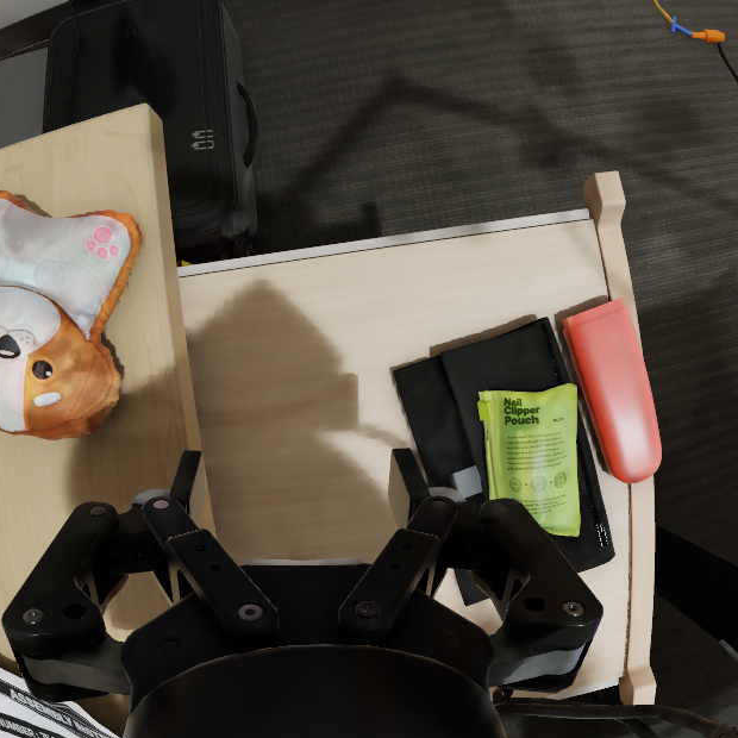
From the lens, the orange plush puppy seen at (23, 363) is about 22.2 centimeters away.
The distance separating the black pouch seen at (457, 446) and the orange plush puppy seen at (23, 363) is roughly 25.1 centimeters.
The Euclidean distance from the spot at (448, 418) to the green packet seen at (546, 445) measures 6.4 centimeters.
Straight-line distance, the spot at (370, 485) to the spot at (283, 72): 99.0 centimeters.
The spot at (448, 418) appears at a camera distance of 34.4 centimeters.
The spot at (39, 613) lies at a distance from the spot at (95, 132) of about 27.8 centimeters.
